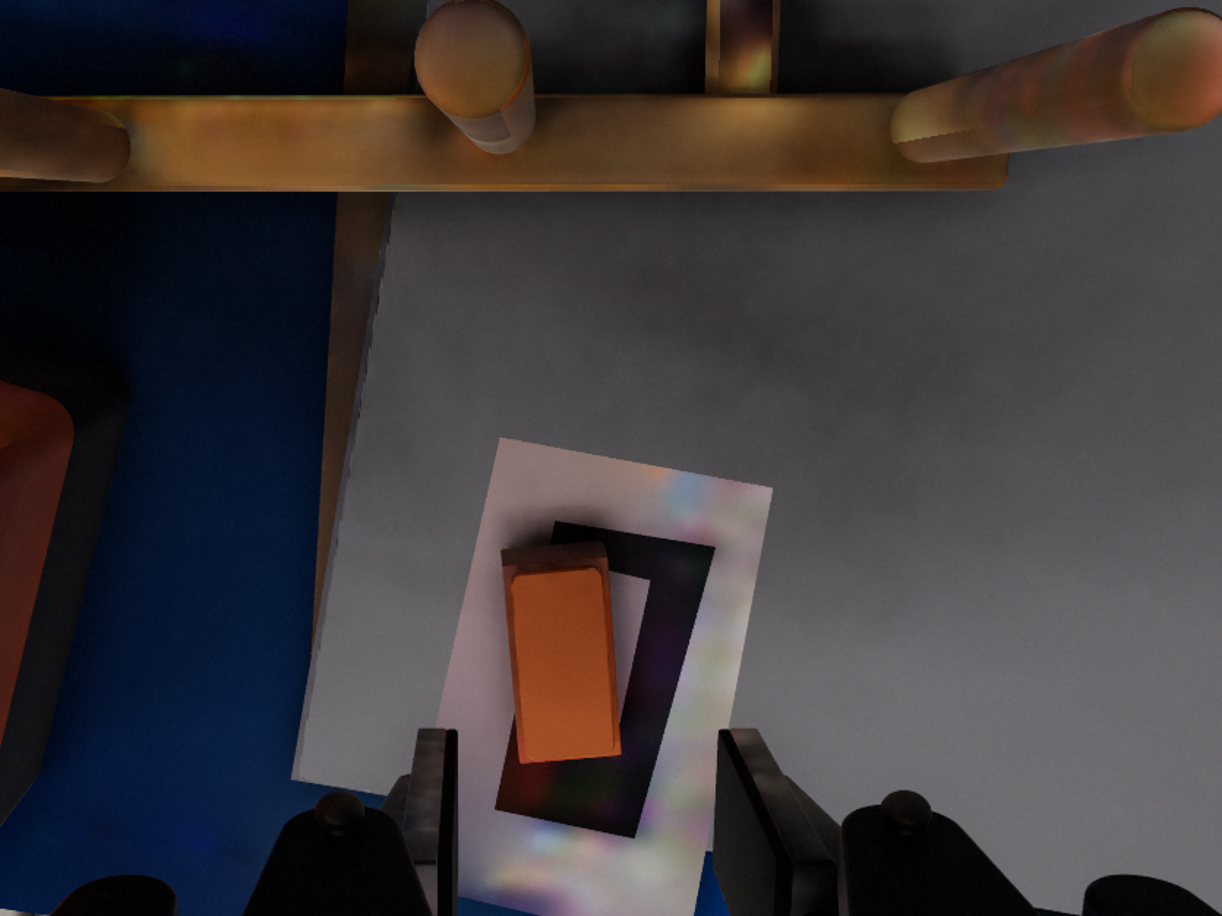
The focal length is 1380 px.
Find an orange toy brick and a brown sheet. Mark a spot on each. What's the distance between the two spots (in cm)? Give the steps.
Orange toy brick: at (546, 587), depth ≈ 20.4 cm
Brown sheet: at (349, 308), depth ≈ 20.8 cm
Gap in the image plane ≈ 5.1 cm
Depth gap = 20.8 - 20.4 = 0.4 cm
Straight-line distance = √(gap in the image plane² + depth gap²) = √(5.1² + 0.4²) = 5.1 cm
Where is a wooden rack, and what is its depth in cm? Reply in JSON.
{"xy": [1137, 79], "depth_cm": 10.6}
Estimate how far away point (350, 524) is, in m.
0.213
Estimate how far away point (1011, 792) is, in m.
0.225
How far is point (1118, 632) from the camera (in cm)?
21.8
